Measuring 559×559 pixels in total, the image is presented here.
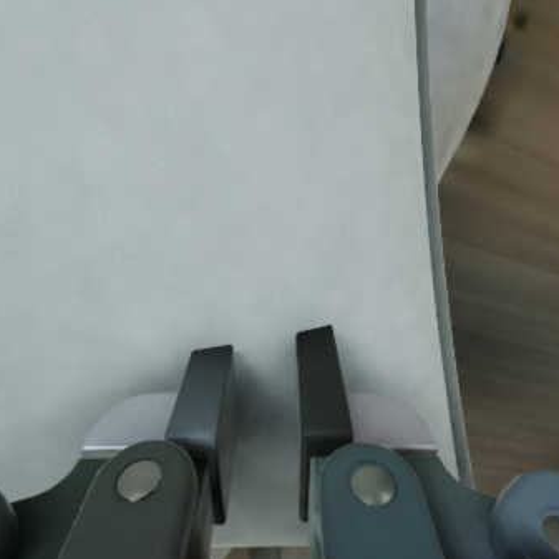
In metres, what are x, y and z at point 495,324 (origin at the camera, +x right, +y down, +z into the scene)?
(0.492, 0.099, 0.884)

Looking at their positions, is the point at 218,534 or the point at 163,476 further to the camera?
the point at 218,534

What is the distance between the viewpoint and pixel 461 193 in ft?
2.397

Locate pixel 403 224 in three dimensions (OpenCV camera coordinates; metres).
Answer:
(0.025, -0.011, 0.078)

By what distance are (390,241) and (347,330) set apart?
0.019 metres

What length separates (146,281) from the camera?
0.203 feet

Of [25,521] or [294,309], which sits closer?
[25,521]

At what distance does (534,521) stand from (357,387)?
4.3cm

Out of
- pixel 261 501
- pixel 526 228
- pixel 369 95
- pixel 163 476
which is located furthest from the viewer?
pixel 526 228

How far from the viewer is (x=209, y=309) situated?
0.066m

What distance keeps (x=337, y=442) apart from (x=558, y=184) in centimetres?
91.1

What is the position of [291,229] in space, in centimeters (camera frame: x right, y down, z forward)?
(0.2, -0.9, 6.6)

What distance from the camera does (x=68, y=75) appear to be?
5.0 cm

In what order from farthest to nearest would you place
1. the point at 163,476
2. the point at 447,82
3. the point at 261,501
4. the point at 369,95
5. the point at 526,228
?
1. the point at 526,228
2. the point at 447,82
3. the point at 261,501
4. the point at 369,95
5. the point at 163,476

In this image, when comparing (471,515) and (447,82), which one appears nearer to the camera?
(471,515)

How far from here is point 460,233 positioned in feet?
2.518

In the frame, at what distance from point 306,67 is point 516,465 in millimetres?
1375

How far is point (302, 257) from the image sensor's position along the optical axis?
0.068m

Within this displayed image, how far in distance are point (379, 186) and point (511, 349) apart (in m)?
1.023

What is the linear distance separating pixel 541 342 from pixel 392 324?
105.2cm

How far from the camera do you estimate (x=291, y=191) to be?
64 mm

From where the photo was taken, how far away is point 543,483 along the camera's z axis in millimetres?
44

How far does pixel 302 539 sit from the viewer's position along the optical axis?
10.4 centimetres
